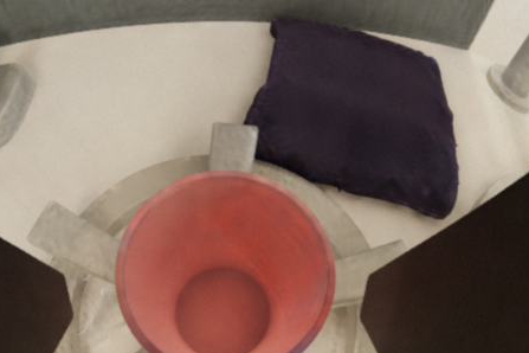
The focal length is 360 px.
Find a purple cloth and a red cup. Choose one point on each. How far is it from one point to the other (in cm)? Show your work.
Purple cloth: pixel (346, 138), depth ~ 15.3 cm
Red cup: pixel (204, 260), depth ~ 11.2 cm
Gap across the image ~ 7.9 cm
Depth gap = 15.3 - 11.2 = 4.1 cm
Straight-line distance = sqrt(gap across the image**2 + depth gap**2) = sqrt(7.9**2 + 4.1**2) = 8.9 cm
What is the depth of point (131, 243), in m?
0.071
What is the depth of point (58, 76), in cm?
18.3
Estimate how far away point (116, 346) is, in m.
0.125
